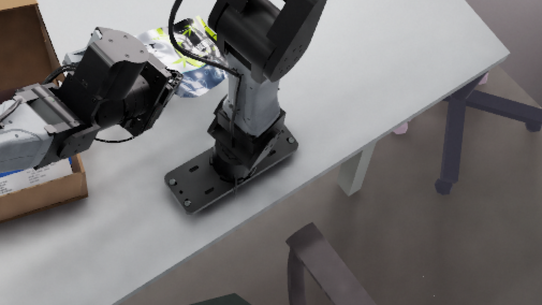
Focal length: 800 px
Question: distance from the chair at 327,273 to the point at 293,45?
Answer: 58cm

Question: Range to the point at 437,77?
Answer: 130cm

Question: How far away does the chair at 327,273 sit from the point where this was shot?
Answer: 128cm

